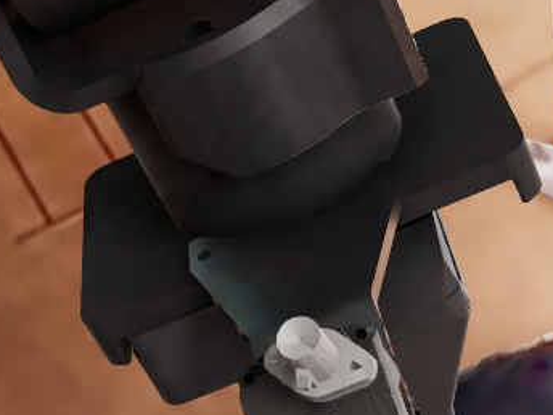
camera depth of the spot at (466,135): 0.30 metres.
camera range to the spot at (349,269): 0.28 metres.
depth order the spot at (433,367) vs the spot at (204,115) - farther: The spot at (433,367).
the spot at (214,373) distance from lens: 0.31 metres.
